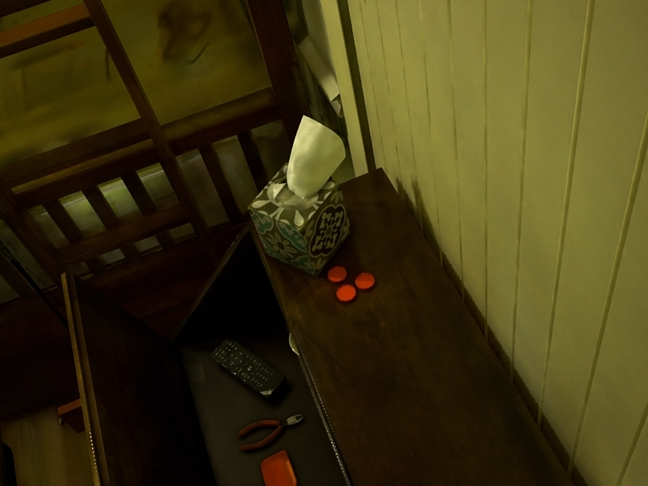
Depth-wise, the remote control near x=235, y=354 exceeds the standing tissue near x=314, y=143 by 0.28 m.
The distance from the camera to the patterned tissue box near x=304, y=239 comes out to 1.19 m.
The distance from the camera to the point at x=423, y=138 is 1.13 m.
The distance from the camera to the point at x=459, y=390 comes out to 1.10 m.
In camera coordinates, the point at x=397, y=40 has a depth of 1.06 m.
